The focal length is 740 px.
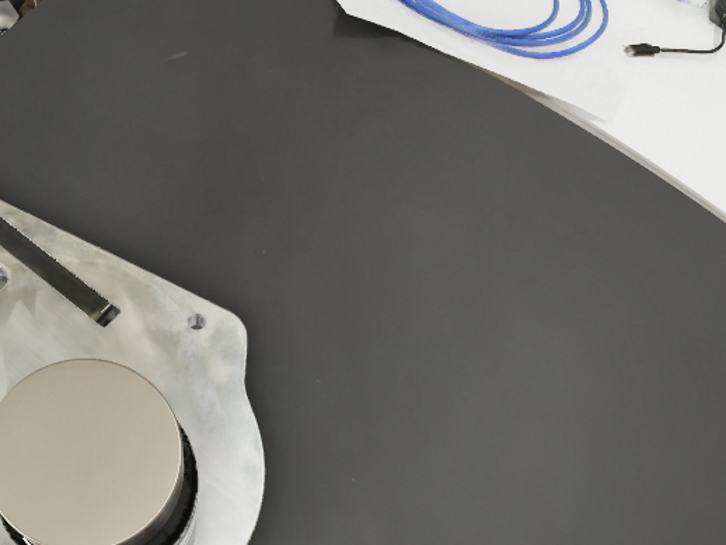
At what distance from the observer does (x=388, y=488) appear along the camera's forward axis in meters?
0.332

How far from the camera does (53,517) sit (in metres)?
0.169

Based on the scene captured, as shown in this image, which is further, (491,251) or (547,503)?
(491,251)

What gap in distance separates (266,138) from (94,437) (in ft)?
0.872

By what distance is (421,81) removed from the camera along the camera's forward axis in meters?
0.467

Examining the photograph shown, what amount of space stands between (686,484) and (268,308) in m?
0.243

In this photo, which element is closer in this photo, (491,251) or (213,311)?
(213,311)

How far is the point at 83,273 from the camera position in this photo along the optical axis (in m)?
0.331

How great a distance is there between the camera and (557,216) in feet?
1.426

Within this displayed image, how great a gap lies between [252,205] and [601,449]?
224mm

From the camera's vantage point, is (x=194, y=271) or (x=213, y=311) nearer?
(x=213, y=311)

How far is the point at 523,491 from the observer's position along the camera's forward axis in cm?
34.6

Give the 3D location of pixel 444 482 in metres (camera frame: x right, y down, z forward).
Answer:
(0.041, 0.097, 0.340)

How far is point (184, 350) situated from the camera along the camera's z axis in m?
0.323

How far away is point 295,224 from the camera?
392 millimetres

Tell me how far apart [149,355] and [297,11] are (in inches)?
10.71

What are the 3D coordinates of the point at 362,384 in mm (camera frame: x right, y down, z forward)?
(0, 54, 355)

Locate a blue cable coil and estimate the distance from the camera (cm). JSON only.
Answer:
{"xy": [491, 34], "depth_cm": 52.2}
